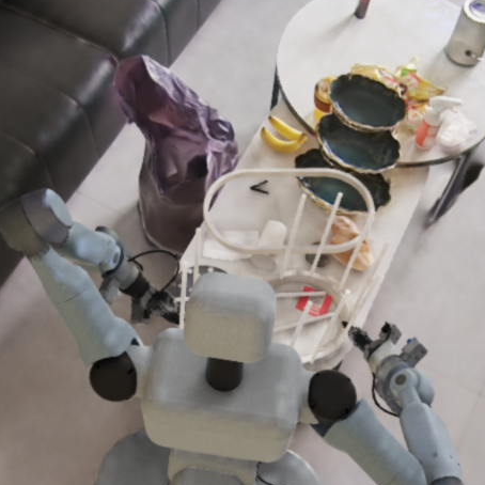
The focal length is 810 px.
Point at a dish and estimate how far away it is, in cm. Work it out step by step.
Location: (356, 97)
Opposite edges: (328, 86), (405, 118)
Apparent size = √((405 − 328)² + (118 − 86)²) = 83 px
True size ≈ 20.3 cm
Distance = focal length × true size / apparent size = 810 × 20.3 / 83 = 198.1 cm
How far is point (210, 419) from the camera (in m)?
1.517
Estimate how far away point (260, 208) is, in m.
2.213
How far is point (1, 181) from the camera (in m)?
2.256
